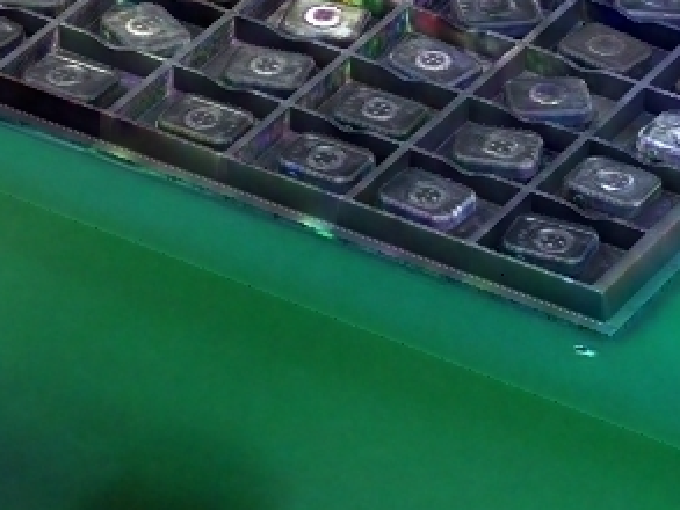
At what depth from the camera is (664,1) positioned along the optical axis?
3.094 metres

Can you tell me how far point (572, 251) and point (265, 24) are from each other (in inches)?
10.64

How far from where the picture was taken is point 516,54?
3035 mm

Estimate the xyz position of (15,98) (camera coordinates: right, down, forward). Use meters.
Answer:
(-0.179, -0.086, 3.000)

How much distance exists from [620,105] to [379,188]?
15.6 centimetres

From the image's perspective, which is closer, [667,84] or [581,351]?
[581,351]

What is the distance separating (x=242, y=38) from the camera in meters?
3.064

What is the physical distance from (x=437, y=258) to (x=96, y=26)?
29.7 centimetres

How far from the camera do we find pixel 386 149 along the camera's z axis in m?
2.960

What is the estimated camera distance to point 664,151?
2969mm

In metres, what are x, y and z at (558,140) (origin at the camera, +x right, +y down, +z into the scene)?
(0.119, -0.063, 2.976)

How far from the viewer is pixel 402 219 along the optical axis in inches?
113.92

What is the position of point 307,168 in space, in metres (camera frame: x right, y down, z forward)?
(-0.018, -0.047, 2.941)

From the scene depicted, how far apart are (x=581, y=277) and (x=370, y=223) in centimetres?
11.8

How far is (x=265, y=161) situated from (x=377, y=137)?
62 millimetres

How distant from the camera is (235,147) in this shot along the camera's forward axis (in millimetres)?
2947

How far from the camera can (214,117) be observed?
2979mm

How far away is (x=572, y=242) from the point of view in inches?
113.71

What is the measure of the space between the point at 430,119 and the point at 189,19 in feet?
0.541
